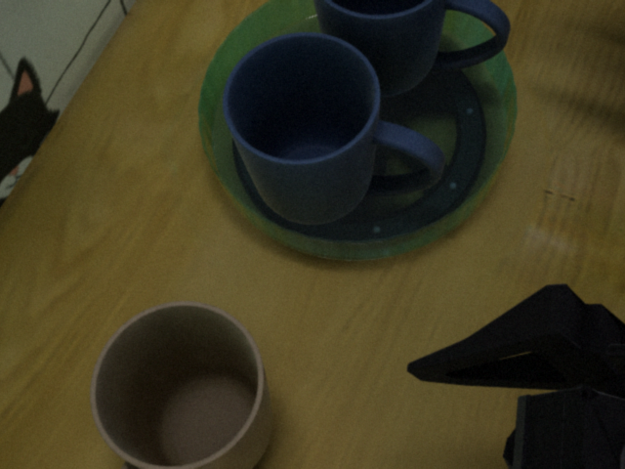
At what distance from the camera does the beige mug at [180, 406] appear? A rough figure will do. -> 54 centimeters
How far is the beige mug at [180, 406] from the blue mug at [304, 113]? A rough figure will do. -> 20 centimeters
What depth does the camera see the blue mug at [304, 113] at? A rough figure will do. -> 58 centimeters
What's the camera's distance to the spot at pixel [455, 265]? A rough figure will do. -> 57 centimeters
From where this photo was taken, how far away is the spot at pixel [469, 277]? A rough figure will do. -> 57 centimeters
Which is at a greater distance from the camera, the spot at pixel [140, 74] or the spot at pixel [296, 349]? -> The spot at pixel [140, 74]
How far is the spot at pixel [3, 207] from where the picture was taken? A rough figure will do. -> 62 centimeters
